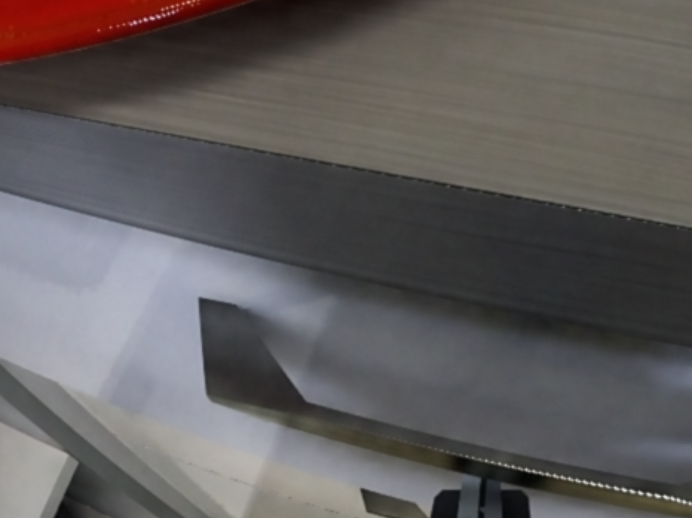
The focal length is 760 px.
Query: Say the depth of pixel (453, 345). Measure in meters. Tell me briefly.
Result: Measured from the camera, pixel (453, 345) is 0.185m away.
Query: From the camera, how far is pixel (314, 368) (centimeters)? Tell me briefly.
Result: Seen from the camera, pixel (314, 368) lies at a depth of 23.2cm.
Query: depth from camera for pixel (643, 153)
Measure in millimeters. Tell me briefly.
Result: The distance between the lens and pixel (643, 153) is 122mm.
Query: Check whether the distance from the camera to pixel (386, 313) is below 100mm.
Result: No
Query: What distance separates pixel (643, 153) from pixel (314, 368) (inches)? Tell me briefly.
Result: Taking depth into account, pixel (643, 153) and pixel (314, 368) are 5.3in apart.
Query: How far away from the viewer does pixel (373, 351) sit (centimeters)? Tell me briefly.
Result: The camera sees pixel (373, 351) at a depth of 20.5cm.
